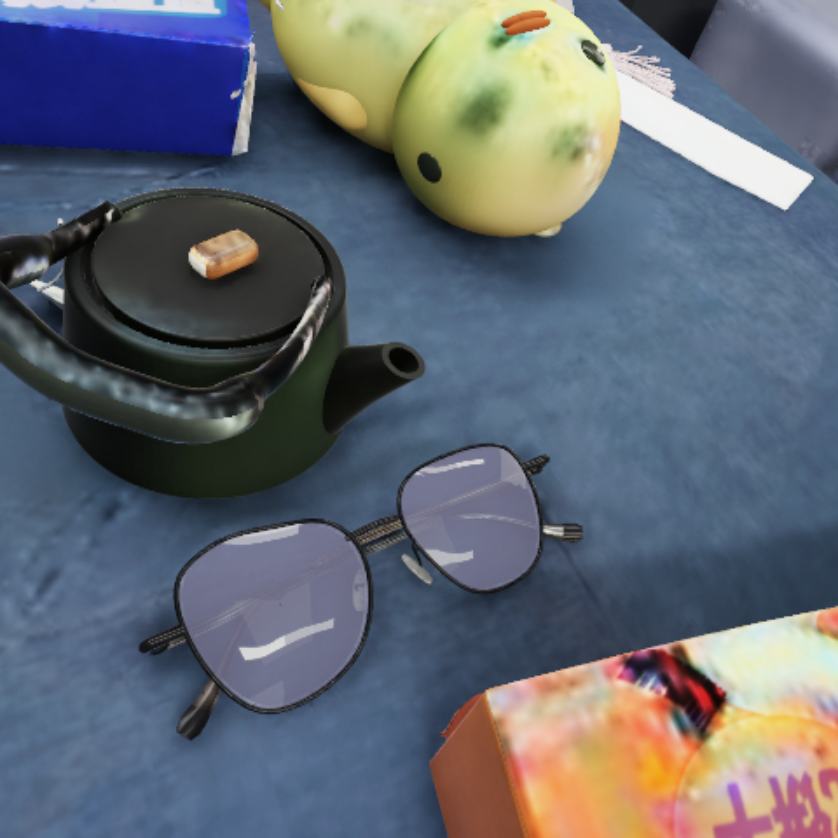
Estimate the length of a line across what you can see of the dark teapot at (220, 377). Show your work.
Actual span ≈ 9.9 cm
Edges: (85, 212), (300, 474)
Apparent span = √((300 − 85)² + (474 − 212)²) = 339 px
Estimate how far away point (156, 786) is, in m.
0.175
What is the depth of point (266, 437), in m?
0.217
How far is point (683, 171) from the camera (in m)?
0.453
